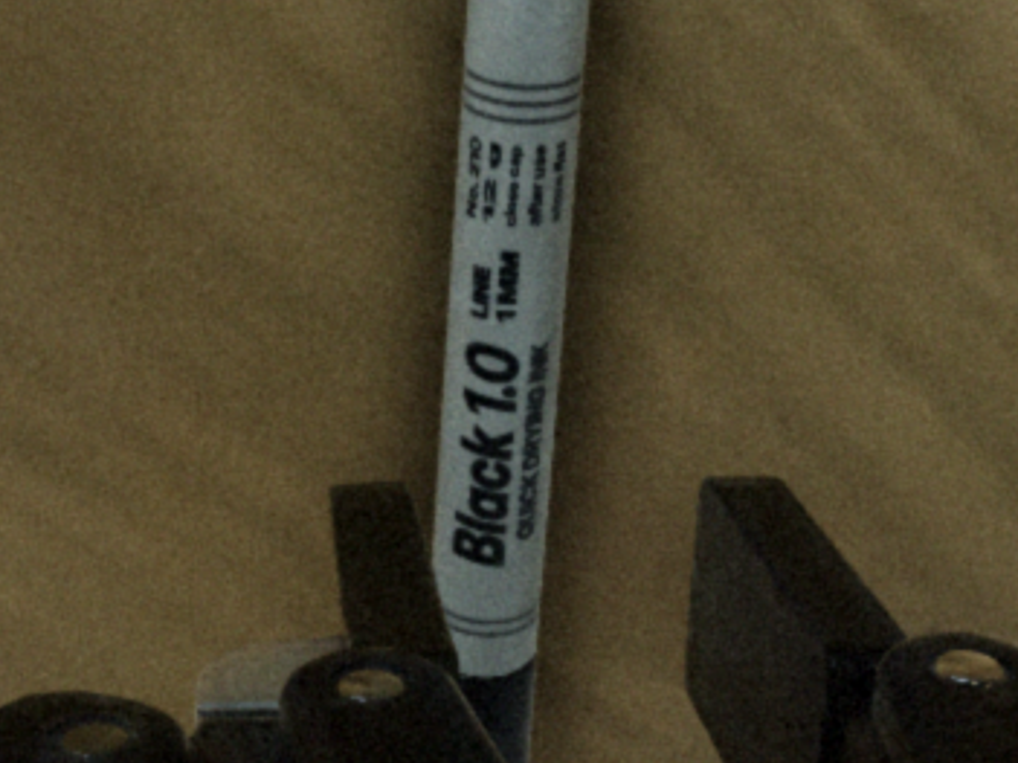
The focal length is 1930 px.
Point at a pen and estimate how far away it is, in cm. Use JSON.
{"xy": [491, 253], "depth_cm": 18.2}
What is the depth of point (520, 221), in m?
0.180
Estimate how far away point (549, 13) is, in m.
0.169
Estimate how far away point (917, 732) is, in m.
0.124
